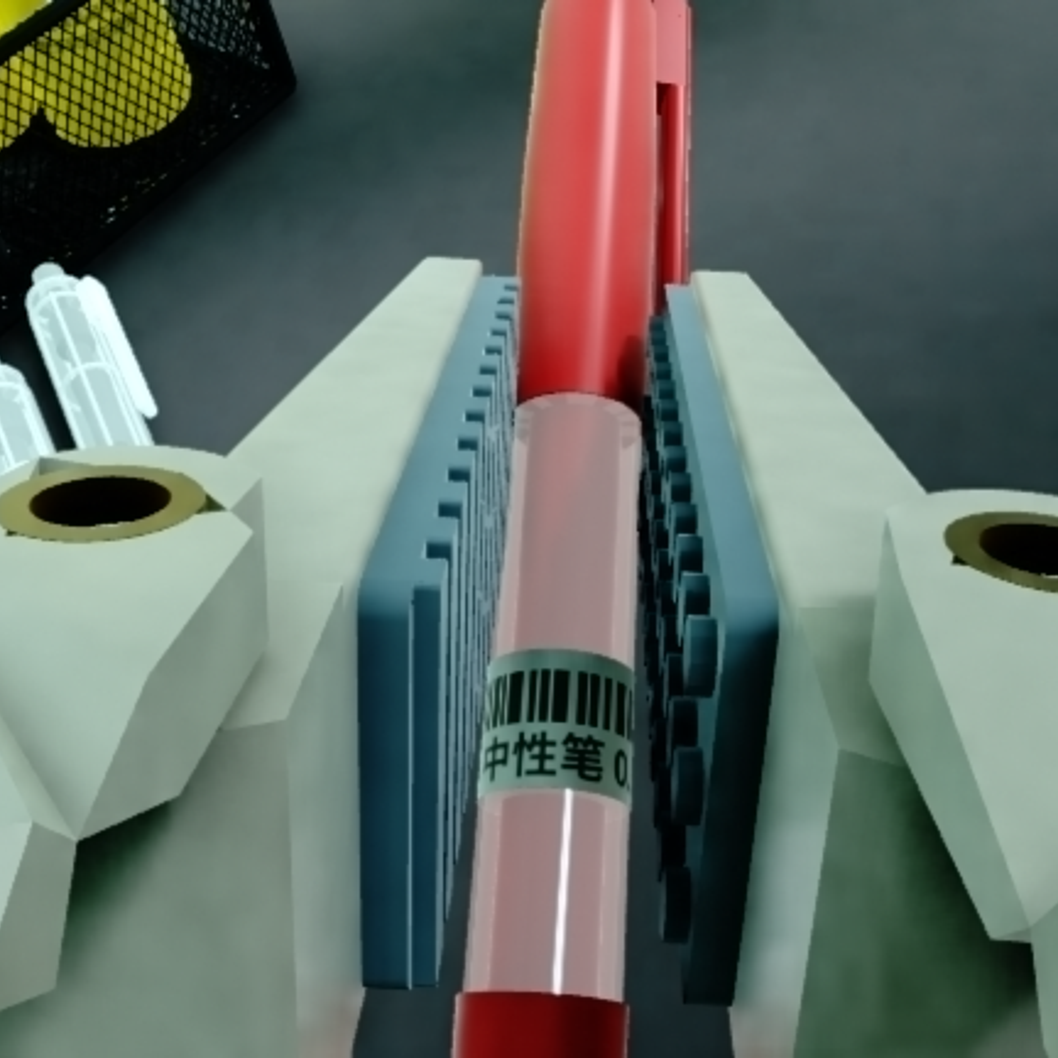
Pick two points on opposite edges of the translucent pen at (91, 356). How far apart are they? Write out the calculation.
Real span ≈ 1.4 cm
Endpoints: (49, 373), (126, 344)
Span in pixels = √((126 - 49)² + (373 - 344)²) = 82 px
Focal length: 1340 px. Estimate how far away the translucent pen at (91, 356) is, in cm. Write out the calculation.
Depth = focal length × real span / span in pixels = 1340 × 1.4 / 82 = 22.9 cm
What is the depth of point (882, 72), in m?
0.265
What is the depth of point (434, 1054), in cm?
16.4
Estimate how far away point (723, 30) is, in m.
0.278
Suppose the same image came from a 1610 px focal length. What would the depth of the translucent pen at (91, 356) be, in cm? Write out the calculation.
Depth = focal length × real span / span in pixels = 1610 × 1.4 / 82 = 27.5 cm
